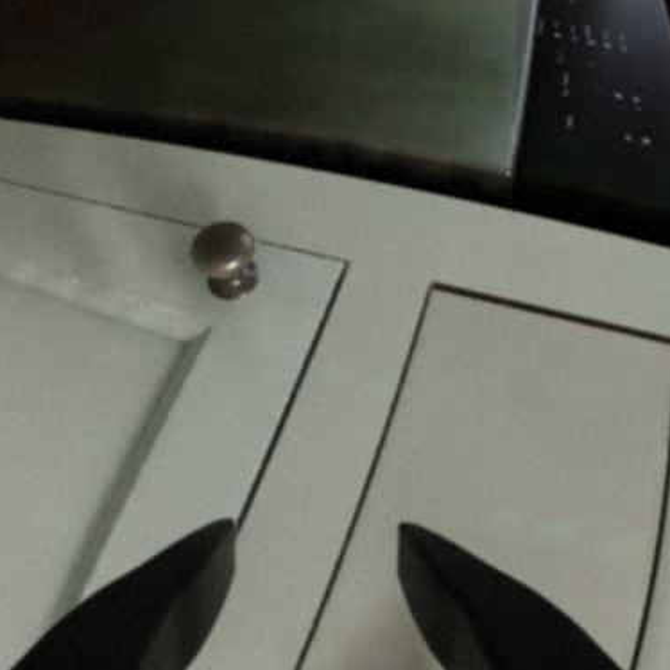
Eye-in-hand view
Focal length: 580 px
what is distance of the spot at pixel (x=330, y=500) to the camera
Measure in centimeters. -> Approx. 22.8cm
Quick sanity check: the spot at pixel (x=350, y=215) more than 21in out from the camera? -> No
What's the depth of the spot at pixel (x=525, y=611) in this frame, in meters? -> Approx. 0.094m
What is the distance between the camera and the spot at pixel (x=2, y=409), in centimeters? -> Approx. 26.5cm
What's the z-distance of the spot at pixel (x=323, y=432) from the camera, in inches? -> Approx. 9.5in
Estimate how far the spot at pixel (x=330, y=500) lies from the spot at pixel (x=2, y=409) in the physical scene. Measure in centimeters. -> Approx. 17.3cm
